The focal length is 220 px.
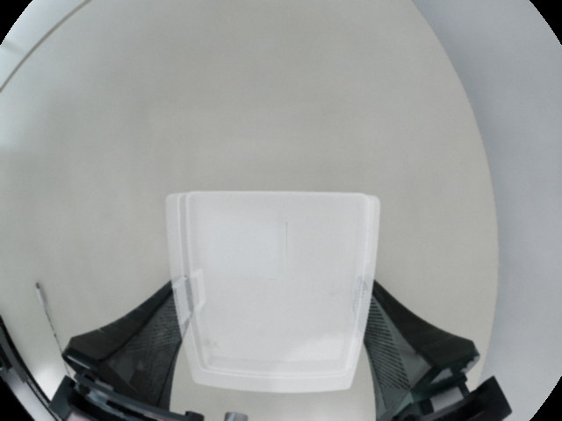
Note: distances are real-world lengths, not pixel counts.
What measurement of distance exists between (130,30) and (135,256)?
19.0 centimetres

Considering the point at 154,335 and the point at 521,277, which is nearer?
the point at 154,335

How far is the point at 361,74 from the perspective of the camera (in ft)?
0.417

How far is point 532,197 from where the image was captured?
9.3 cm

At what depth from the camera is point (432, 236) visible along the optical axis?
134 millimetres

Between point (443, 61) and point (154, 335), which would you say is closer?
point (154, 335)

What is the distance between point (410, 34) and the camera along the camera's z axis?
0.126 meters

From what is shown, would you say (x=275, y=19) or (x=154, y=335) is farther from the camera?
(x=275, y=19)

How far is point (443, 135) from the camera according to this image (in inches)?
5.16

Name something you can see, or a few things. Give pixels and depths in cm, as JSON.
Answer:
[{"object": "clear case", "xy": [280, 260], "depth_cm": 8.7}]

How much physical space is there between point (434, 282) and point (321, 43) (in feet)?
0.633

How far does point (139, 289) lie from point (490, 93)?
1.003 ft

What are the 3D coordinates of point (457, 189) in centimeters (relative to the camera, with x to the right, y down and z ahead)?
(13.4, -1.6, 13.3)

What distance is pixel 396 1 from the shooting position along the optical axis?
0.124 metres

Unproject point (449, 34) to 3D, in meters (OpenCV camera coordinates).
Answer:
(0.147, -0.154, 0.113)

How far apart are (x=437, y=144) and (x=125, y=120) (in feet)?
0.738

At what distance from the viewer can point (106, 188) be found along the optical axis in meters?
0.125

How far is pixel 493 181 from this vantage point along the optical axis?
134 millimetres
